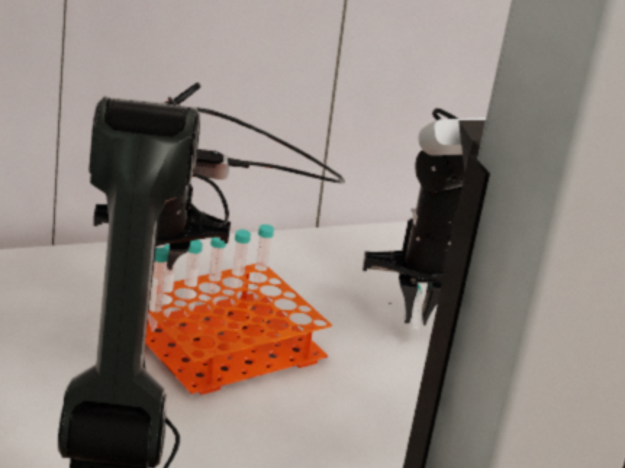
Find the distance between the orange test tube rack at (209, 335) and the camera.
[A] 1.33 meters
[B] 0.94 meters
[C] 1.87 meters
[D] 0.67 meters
[C] 1.87 meters

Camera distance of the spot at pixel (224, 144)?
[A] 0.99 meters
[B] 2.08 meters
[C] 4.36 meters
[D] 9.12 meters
[B] 2.08 meters

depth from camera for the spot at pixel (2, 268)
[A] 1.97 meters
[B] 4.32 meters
[A] 1.97 meters

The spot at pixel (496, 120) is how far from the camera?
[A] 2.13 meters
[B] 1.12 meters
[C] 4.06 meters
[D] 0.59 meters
[B] 1.12 meters

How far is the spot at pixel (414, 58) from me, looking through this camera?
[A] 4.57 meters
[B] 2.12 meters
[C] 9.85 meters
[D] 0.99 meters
[B] 2.12 meters

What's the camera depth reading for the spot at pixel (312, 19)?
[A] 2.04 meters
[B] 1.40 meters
[A] 2.04 meters

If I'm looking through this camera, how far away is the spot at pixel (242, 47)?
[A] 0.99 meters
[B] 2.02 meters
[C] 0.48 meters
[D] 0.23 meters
[B] 2.02 meters

